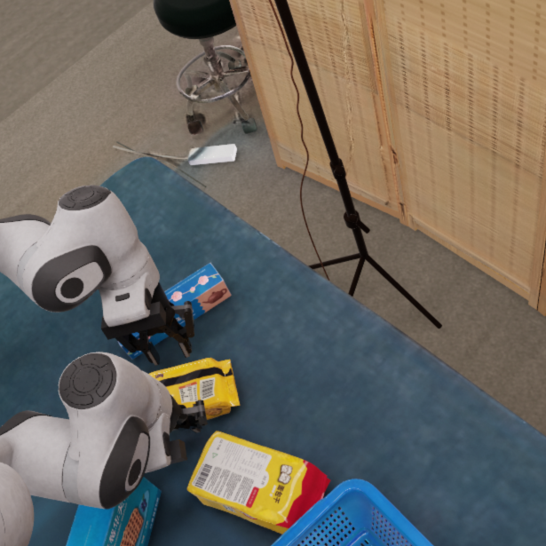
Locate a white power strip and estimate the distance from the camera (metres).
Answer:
[204, 153], 2.680 metres

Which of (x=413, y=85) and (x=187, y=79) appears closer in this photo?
(x=413, y=85)

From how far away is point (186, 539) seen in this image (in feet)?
3.677

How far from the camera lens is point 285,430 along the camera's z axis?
1181 mm

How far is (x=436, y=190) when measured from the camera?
202.1 cm

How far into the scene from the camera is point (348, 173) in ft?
7.607

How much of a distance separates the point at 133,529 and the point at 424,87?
117.5 centimetres

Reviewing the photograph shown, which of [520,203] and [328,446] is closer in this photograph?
[328,446]

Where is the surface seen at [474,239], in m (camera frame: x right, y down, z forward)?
(0.559, -0.094, 2.060)

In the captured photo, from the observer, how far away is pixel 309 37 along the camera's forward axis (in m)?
1.924

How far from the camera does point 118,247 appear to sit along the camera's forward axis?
1045 mm

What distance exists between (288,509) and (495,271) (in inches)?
49.94

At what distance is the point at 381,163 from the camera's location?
215.1cm

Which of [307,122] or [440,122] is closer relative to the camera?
[440,122]

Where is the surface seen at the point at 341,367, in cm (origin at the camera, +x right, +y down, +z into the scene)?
(11.2, 15.6, 121.8)

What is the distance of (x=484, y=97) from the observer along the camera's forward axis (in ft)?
5.257

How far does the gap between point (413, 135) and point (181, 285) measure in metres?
0.873

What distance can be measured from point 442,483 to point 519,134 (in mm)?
847
